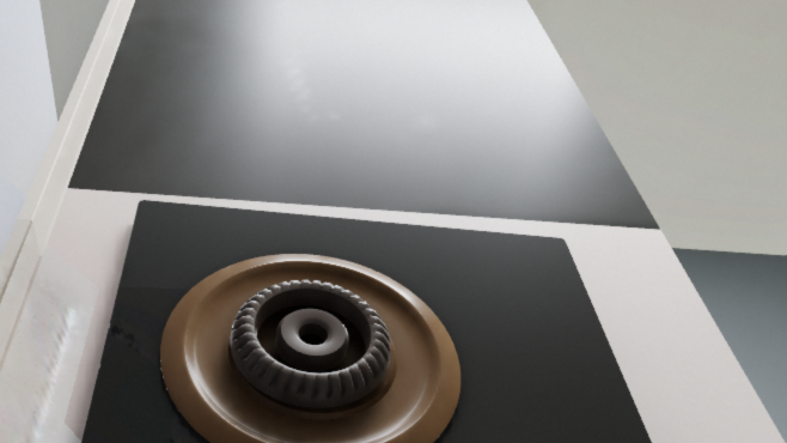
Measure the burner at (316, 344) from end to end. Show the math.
Actual span ≈ 11.7 cm
Edge pixels: (231, 344), (391, 344)
Span in pixels = 391 - 231 = 160 px
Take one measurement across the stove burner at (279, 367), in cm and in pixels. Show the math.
Actual span ≈ 22.1 cm
Edge pixels: (161, 367), (460, 367)
Span in pixels = 460 - 161 = 299 px
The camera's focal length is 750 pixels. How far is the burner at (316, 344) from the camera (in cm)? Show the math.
Distance = focal length × actual span / span in pixels = 750 × 11.7 / 160 = 54.8 cm
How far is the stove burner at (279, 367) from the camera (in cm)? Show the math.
Distance = focal length × actual span / span in pixels = 750 × 22.1 / 299 = 55.4 cm
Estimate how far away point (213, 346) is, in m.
0.552
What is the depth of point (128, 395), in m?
0.511
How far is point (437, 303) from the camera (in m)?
0.625
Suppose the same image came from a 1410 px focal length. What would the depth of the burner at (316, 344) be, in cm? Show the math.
Distance = focal length × actual span / span in pixels = 1410 × 11.7 / 160 = 103.1 cm
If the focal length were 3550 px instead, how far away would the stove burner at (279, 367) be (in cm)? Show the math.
Distance = focal length × actual span / span in pixels = 3550 × 22.1 / 299 = 262.4 cm
